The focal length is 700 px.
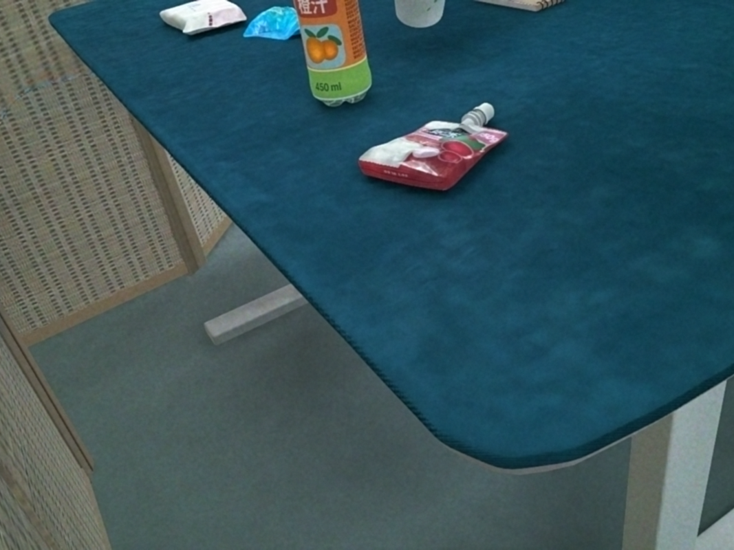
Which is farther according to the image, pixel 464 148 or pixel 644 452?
pixel 644 452

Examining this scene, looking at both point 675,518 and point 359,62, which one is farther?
point 675,518

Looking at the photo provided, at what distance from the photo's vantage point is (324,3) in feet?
2.128

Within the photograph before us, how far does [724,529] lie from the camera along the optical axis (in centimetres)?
103.2

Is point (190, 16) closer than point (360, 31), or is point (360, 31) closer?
point (360, 31)

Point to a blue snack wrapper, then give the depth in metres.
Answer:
(264, 27), 0.994 metres

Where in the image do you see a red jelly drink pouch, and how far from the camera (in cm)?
[419, 150], 54.0 cm

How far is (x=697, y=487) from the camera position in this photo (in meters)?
0.794

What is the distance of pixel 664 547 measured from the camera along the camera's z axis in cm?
82.1

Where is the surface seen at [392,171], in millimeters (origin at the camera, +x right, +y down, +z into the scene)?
(20, -81, 541)

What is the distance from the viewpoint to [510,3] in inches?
35.81

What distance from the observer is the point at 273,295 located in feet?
5.630

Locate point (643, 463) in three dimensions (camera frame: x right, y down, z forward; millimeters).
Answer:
(305, 208, 763)

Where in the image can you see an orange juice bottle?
(329, 36)

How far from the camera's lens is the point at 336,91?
697 millimetres

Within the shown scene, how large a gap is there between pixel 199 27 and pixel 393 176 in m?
0.618

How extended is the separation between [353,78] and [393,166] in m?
0.194

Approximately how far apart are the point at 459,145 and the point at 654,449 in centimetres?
41.3

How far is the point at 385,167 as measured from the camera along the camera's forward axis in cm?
54.4

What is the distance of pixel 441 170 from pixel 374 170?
61 millimetres
